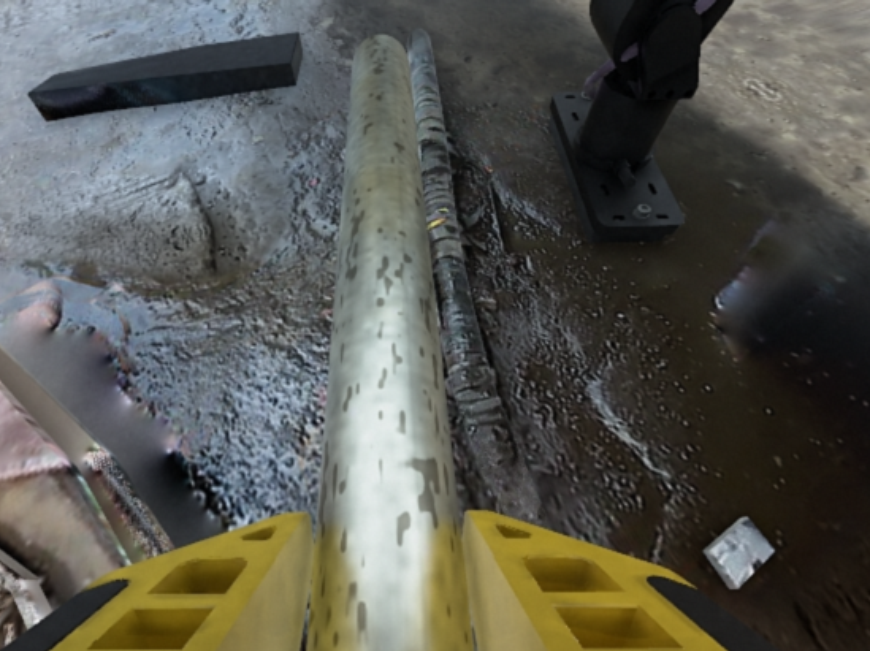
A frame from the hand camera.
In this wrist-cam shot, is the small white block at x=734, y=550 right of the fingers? yes
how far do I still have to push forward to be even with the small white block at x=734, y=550 104 millimetres
